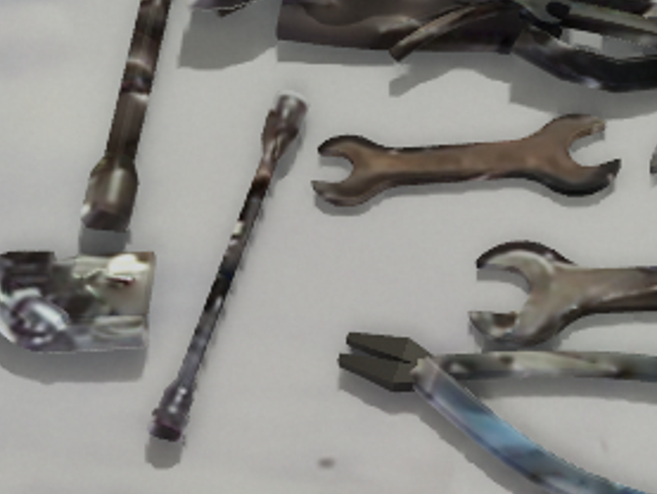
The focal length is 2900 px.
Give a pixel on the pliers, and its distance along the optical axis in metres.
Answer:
(473, 416), 1.281 metres

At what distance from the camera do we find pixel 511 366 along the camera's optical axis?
4.240 feet

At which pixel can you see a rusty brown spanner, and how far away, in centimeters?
[480, 162], 135.1 centimeters

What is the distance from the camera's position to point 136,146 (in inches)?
53.93

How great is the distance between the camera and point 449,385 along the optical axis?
128.9cm

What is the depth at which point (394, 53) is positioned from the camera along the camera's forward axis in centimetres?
137.4

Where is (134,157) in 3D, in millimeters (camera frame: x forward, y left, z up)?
(1367, 91, 42)

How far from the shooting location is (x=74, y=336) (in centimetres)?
131.8

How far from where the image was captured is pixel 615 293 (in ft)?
4.298

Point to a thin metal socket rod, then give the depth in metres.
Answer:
(285, 105), 1.364 metres

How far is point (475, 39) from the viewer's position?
4.524 feet

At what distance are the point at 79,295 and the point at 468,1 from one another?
0.236 metres

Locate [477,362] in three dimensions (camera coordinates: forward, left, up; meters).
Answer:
(1.295, -0.067, -0.051)

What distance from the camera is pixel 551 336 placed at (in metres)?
1.307
